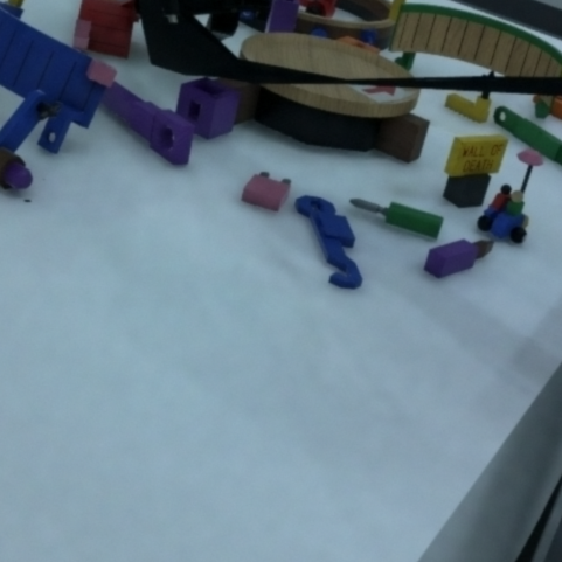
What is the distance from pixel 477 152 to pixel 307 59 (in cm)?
20.4

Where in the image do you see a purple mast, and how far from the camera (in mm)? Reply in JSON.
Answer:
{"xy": [137, 110], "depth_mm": 1053}

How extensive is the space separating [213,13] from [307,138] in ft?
0.492

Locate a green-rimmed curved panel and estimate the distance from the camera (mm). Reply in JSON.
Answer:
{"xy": [512, 43], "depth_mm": 1347}

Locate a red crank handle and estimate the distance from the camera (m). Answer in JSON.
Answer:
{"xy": [326, 4], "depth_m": 1.452}

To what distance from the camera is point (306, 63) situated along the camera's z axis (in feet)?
3.858

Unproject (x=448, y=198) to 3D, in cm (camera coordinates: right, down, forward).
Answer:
(13.9, -6.9, 109.1)

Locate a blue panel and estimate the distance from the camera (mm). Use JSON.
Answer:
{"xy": [77, 85], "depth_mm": 997}

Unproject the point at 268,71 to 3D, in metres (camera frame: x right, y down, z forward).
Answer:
(-0.010, -0.165, 1.043)

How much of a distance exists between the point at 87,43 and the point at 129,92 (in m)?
0.139

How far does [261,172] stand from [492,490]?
337mm

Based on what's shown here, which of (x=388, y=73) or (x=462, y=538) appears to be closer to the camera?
(x=462, y=538)

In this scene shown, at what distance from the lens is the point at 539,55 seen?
4.346 ft

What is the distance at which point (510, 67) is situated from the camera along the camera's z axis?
1355 mm

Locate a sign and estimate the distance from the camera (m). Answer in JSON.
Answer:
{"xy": [466, 157], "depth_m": 1.064}

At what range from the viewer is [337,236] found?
96.0 centimetres

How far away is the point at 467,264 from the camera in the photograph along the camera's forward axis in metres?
0.975

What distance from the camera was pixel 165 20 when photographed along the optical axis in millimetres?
1142

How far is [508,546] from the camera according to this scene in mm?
1020

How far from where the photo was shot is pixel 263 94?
1133mm

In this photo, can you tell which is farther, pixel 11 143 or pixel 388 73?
pixel 388 73

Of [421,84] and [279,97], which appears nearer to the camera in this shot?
[421,84]
